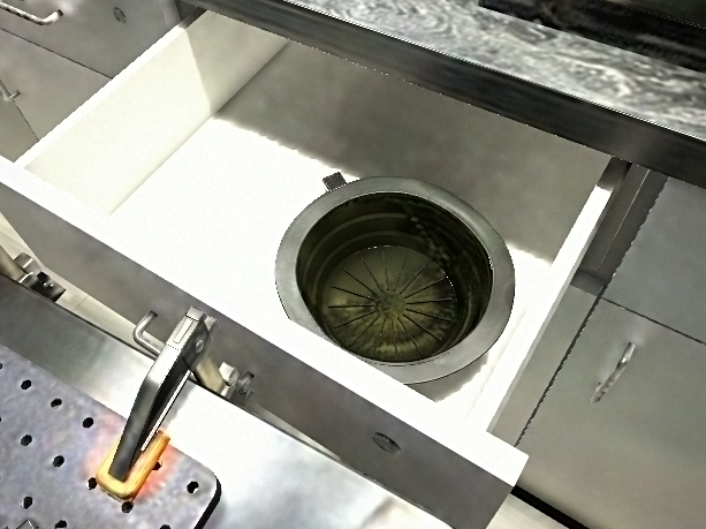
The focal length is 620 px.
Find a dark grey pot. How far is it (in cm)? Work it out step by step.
Location: (434, 309)
Edge pixels: (297, 214), (503, 331)
Span in pixels = sqrt((503 - 297)^2 + (331 - 214)^2) = 237 px
True span ≈ 19.1 cm
Distance from the camera = focal length * true span / span in pixels = 620 * 19.1 / 237 = 50.0 cm
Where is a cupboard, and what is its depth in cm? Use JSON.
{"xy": [33, 82], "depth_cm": 96.0}
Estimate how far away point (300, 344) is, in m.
0.377
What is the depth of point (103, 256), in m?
0.463
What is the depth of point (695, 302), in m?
0.501
